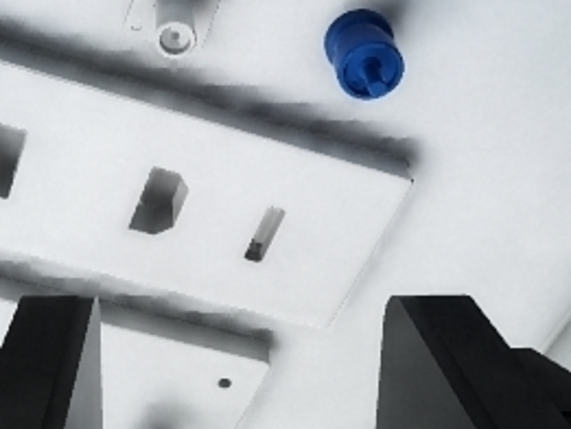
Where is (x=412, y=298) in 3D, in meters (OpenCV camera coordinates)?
(0.011, 0.007, 0.086)

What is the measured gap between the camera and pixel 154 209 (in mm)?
229

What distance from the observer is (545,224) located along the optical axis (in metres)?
0.243

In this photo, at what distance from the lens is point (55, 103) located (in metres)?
0.197

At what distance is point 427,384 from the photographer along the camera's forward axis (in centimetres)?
7.7

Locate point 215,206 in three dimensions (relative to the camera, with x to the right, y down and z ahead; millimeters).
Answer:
(-17, -2, 218)

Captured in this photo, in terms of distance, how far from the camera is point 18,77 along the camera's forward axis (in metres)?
0.192

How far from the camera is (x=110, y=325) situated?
0.778 ft

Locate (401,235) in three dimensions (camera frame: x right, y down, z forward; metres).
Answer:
(0.028, 0.005, 0.240)

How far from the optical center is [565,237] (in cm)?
24.7

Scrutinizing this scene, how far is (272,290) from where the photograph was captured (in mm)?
236

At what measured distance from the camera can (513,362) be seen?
7.6 centimetres
